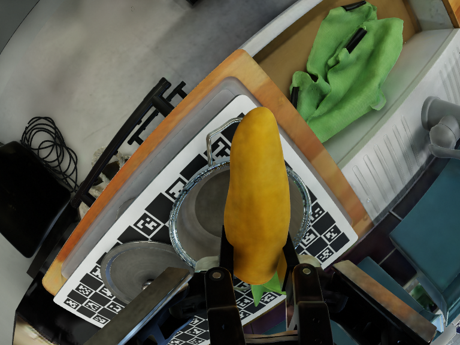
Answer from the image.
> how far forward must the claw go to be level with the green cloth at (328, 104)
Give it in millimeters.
183
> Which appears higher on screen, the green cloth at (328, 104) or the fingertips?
the green cloth at (328, 104)
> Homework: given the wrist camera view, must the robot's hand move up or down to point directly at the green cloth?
up
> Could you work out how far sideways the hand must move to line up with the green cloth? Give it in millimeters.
right by 117
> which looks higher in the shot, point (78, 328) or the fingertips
the fingertips
